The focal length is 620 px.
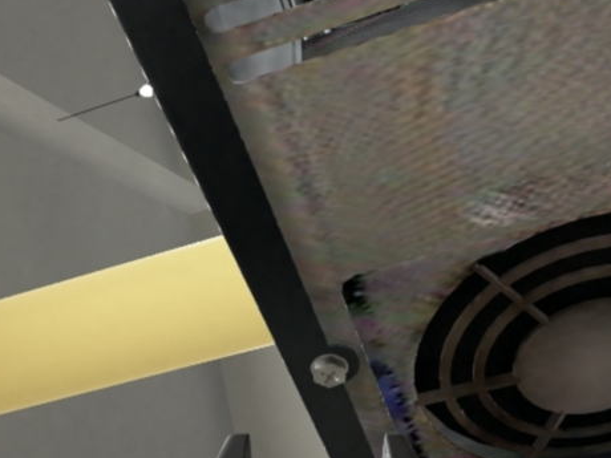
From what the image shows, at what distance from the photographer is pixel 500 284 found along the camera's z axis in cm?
12.0

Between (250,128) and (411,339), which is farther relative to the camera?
(411,339)

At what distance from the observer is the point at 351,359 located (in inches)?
5.03

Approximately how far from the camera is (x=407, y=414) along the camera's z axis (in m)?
0.142

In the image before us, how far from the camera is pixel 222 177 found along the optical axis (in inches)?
4.04

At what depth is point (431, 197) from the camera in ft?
0.355

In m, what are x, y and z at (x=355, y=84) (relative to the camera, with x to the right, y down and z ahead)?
(0.008, -0.023, 0.096)

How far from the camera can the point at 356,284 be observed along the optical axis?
0.395ft

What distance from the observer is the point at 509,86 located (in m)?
0.097

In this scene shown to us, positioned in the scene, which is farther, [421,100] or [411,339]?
[411,339]

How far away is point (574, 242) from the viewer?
4.59 inches

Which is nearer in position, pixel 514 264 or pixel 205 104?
pixel 205 104

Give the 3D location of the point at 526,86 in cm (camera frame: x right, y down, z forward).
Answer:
(3.5, -2.2, 9.7)

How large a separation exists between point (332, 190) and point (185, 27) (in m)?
0.037

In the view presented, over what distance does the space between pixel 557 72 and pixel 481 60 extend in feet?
0.040

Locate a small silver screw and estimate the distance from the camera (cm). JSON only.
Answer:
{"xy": [323, 371], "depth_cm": 12.6}

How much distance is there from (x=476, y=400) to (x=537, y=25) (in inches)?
3.57
